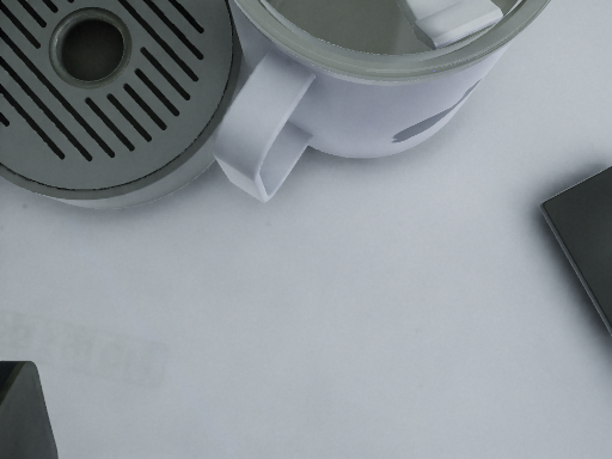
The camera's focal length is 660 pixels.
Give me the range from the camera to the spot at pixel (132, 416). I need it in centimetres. 24.5 centimetres
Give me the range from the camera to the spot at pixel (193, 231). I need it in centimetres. 25.1 centimetres
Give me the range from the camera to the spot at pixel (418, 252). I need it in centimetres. 24.9 centimetres
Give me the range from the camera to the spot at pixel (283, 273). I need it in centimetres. 24.9 centimetres
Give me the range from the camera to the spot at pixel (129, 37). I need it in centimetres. 22.7 centimetres
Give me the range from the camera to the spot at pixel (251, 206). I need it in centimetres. 25.1 centimetres
